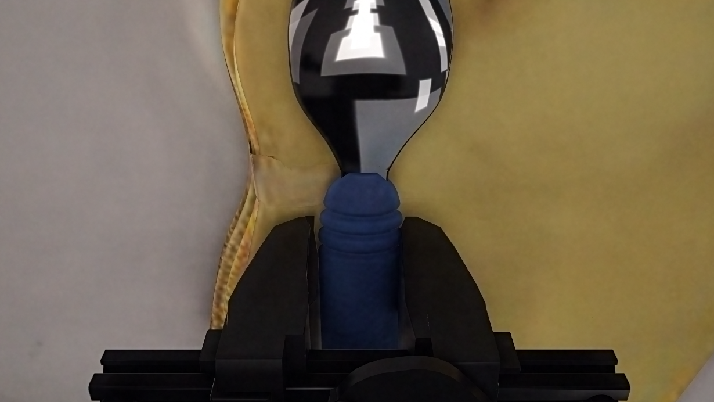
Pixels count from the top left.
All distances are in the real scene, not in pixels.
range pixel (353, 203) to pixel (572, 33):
6 cm
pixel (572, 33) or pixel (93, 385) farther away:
Pixel (572, 33)
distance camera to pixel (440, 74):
13 cm
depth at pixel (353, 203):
15 cm
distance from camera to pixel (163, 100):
17 cm
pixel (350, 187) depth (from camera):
14 cm
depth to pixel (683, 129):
16 cm
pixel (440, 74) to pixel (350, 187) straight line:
3 cm
